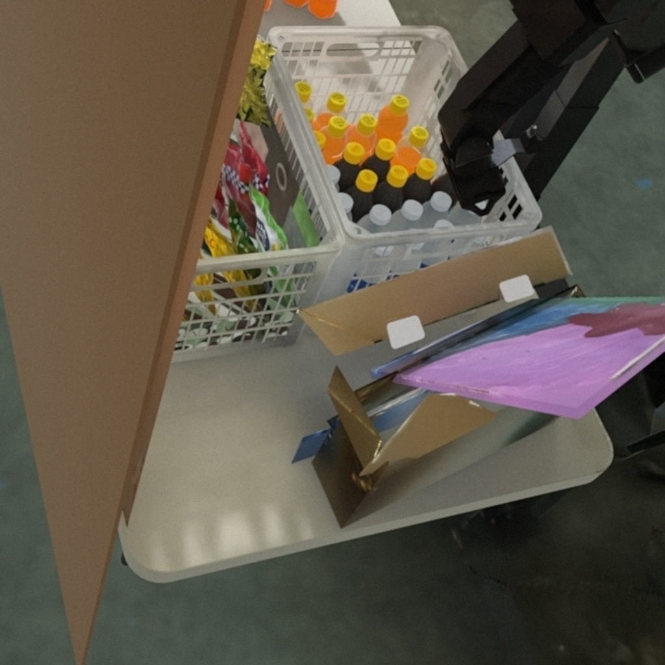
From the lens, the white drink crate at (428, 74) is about 1.63 m away.
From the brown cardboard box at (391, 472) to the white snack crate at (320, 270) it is 0.28 m.
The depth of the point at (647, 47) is 1.31 m.
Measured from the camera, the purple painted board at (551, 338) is 1.22 m away.
